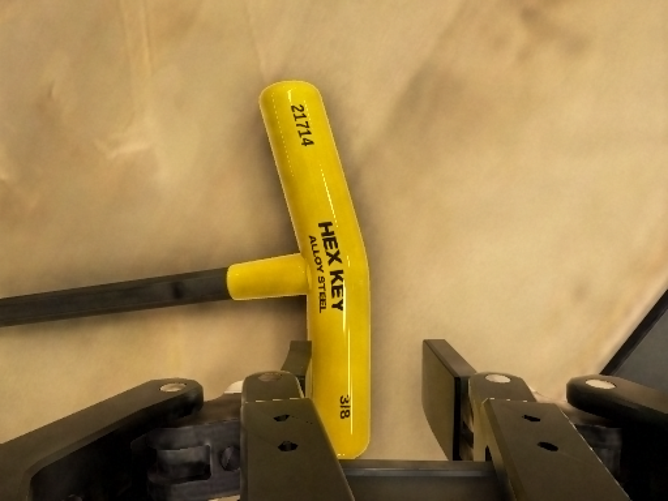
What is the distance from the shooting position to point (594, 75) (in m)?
0.147

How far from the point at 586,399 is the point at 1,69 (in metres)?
0.237

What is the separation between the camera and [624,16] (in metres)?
0.145

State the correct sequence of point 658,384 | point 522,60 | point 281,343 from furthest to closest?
1. point 658,384
2. point 281,343
3. point 522,60

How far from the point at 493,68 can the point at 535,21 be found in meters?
0.020

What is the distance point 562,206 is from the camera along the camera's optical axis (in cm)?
15.1

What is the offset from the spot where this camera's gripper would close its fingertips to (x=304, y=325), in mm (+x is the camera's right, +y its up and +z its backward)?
(-22, 10, -28)

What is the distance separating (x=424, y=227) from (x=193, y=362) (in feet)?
0.341

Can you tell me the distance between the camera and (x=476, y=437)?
0.081 meters

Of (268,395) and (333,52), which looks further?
(333,52)

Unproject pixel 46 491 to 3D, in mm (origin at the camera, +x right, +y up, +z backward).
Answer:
(-39, -33, -61)

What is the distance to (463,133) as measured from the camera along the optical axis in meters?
0.156

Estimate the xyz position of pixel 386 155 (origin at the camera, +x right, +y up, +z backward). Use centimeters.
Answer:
(1.9, 3.4, -16.1)

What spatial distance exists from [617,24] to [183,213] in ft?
0.540

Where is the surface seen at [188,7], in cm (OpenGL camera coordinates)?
(-5.6, 9.3, -17.2)

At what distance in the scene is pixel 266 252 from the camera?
0.560ft

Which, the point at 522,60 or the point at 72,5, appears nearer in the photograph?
the point at 522,60

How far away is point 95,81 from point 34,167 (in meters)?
0.045

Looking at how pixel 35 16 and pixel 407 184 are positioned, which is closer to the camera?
pixel 407 184

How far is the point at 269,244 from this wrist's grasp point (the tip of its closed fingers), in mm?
61

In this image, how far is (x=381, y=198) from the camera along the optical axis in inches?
6.37

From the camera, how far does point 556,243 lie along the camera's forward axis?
0.498 ft

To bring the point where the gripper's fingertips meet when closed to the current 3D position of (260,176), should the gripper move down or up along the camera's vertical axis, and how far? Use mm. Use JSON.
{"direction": "up", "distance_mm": 66}

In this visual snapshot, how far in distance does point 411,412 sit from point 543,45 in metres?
0.135

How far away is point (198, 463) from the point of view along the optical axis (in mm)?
87

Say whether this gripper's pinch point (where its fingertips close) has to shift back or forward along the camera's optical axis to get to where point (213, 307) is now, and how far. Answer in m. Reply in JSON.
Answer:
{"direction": "forward", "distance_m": 0.035}

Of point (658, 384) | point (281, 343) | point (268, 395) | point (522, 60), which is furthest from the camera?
point (658, 384)
